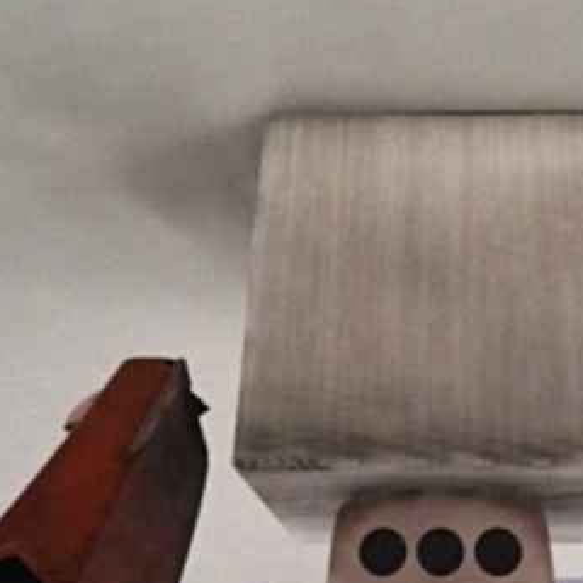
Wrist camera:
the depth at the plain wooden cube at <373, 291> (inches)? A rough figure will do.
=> roughly 4 in
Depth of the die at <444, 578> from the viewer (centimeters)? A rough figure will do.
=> roughly 10 cm
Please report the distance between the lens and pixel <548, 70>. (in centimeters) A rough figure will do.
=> roughly 11 cm
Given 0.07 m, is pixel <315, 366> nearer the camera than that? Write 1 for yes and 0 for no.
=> 0
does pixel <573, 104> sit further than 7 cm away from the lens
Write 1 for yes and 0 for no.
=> 1
